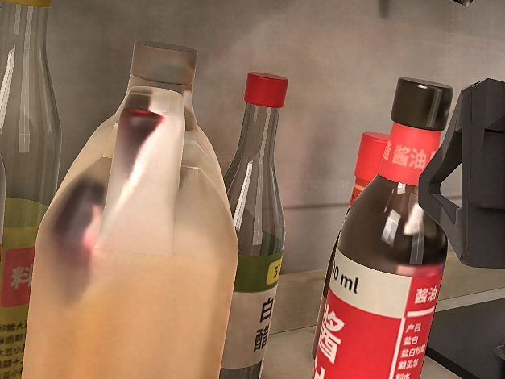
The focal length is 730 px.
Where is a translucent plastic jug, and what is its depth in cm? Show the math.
Pixel: (105, 265)
Edges: (41, 222), (238, 243)
Span in pixels = sqrt((238 - 41)^2 + (243 - 222)^2) = 198 px
Physical span: about 9.1 cm
Depth = focal length * physical span / span in pixels = 730 * 9.1 / 198 = 33.6 cm
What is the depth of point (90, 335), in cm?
33.6
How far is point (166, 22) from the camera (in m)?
0.50
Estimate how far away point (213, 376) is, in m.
0.36
